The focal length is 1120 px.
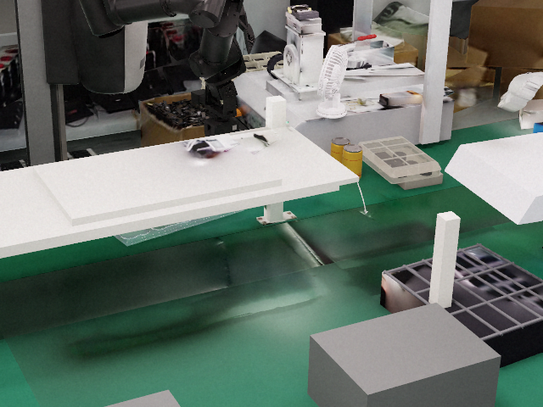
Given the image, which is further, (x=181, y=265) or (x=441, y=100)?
(x=441, y=100)

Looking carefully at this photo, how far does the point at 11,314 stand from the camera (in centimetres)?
251.6

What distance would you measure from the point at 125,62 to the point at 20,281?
0.675 metres

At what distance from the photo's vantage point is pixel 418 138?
3.413 meters

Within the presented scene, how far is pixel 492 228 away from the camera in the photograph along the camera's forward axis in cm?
294.8

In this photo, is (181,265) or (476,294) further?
(181,265)

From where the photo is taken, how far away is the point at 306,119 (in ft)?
10.613

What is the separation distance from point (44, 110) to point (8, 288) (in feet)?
2.099

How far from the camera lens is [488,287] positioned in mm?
2498

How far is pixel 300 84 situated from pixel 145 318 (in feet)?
3.674

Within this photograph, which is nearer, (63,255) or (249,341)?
(249,341)

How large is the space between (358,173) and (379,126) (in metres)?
0.218

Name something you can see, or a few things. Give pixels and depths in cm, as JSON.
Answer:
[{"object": "machine carriage", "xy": [306, 53], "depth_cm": 333.2}, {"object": "crumpled tissue", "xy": [522, 91], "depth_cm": 349.9}, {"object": "white desk fan", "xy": [330, 86], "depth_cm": 327.0}, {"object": "rectangular container", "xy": [397, 159], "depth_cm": 316.5}]

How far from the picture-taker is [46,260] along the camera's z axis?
8.986 ft

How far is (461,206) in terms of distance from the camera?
10.059 feet

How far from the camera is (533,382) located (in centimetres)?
231.6

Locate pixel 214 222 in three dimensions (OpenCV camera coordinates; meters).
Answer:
(-0.151, 0.050, 2.944)

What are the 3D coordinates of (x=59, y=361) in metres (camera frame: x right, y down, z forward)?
(-0.445, 0.333, 2.349)
